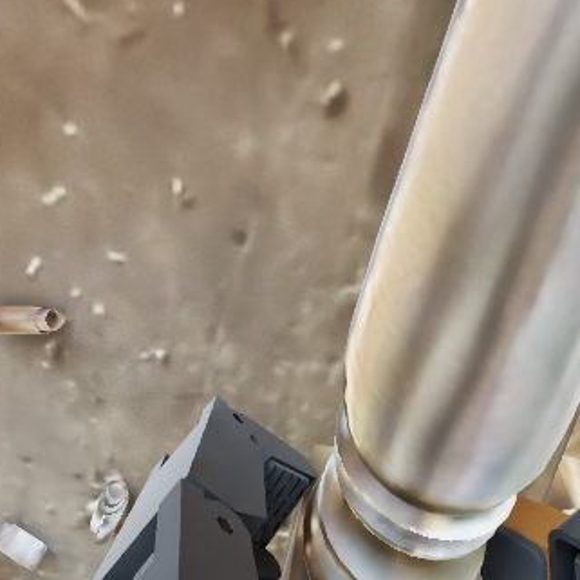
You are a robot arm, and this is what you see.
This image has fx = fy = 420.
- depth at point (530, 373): 69 mm.
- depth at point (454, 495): 88 mm.
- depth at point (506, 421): 75 mm.
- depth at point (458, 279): 68 mm.
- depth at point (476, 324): 68 mm.
